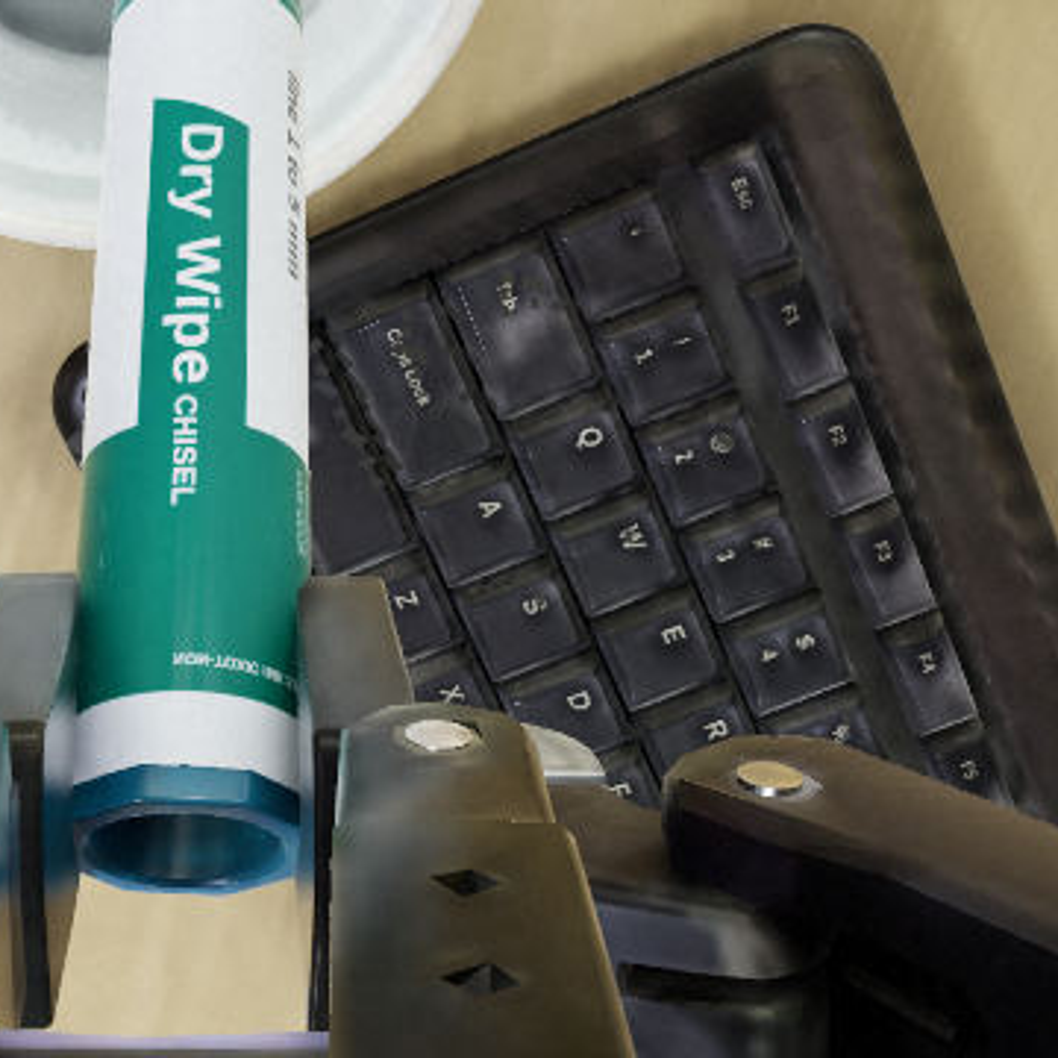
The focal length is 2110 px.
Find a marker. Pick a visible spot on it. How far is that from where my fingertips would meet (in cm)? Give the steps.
Where the fingertips would meet: pixel (190, 691), depth ≈ 17.0 cm
Marker: pixel (183, 77), depth ≈ 18.2 cm
Forward = object depth − fingertip depth = 18.2 − 17.0 = 1.2 cm
Right of the fingertips ≈ -0.1 cm
Down from the fingertips ≈ -5.2 cm
Distance = √(forward² + right² + down²) = √(1.2² + (-0.1)² + (-5.2)²) = 5.3 cm
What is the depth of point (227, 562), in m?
0.158
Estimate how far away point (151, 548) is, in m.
0.159
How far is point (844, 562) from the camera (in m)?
0.349
